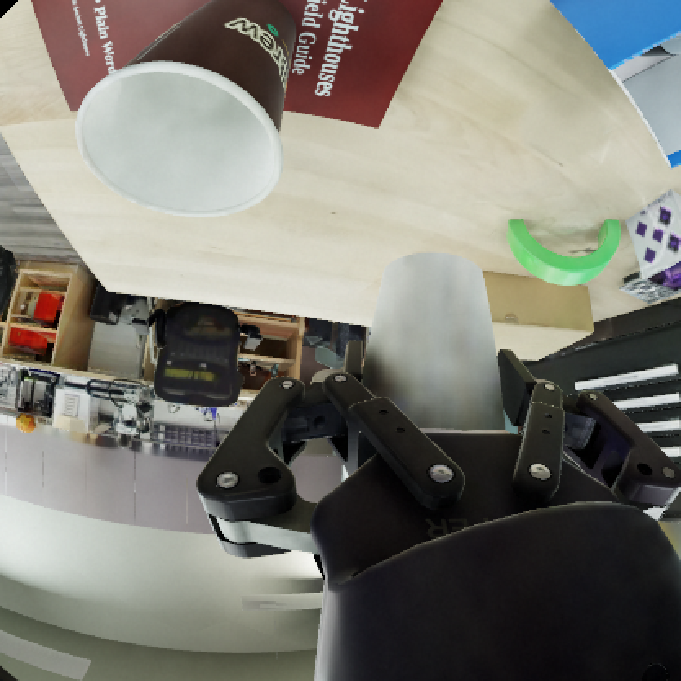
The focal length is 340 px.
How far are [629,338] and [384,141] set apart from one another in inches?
25.12

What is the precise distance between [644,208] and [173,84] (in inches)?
17.69

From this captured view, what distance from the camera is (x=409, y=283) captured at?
0.501 feet

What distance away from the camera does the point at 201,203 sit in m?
0.153

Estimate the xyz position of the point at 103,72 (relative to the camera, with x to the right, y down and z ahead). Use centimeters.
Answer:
(-16.3, -18.1, 14.4)

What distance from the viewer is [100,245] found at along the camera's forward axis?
0.445 meters

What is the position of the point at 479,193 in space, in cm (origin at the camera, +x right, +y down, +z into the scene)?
(14.2, -15.5, 31.7)

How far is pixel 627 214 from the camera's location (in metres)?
0.282

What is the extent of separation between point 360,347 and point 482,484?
8.9cm

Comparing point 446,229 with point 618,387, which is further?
point 618,387

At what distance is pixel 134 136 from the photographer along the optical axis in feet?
0.419

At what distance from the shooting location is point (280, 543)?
0.074 metres

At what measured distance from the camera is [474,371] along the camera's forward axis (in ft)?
0.430

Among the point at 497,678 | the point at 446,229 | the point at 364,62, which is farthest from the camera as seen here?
the point at 446,229

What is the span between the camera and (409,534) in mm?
63

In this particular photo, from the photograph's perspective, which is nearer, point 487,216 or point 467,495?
point 467,495

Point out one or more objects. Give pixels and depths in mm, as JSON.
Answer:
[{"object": "brown coffee cup", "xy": [214, 154], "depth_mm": 157}, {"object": "green arch", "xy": [574, 268], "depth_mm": 308}, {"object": "white box", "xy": [680, 253], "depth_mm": 219}]

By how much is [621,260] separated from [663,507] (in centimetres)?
47.2
